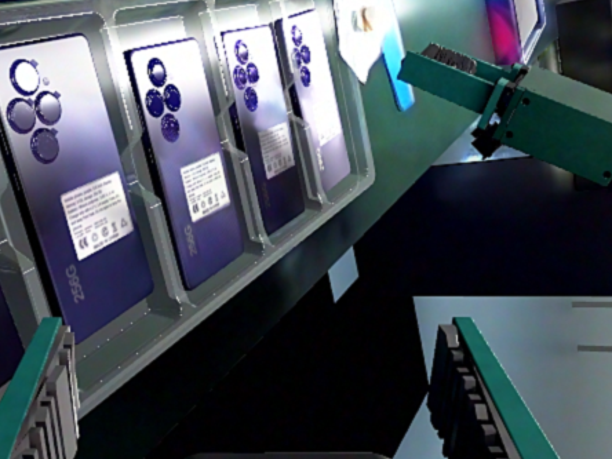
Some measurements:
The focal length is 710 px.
### What's the camera depth reading for the purple phone at (88,195) (mm)?
397

### Measured from the camera, is the spot at pixel (462,392) farther than the spot at pixel (135,75)?
No.

### Pick the farther one: the spot at pixel (495,376) or the spot at pixel (589,90).
spot at pixel (589,90)

### Check which of the spot at pixel (394,31) and the spot at pixel (80,312) is farther from the camera.
spot at pixel (394,31)

### What's the as-the-crow-flies distance from the spot at pixel (80,312) to the purple phone at (88,195) (mm)?
66

### Tell me how far into the scene the spot at pixel (65,361) sits, measured from the camera. I need it in mm.
143

### Distance of the spot at pixel (495,376) relative to the spot at pixel (394,31) (mm)?
793

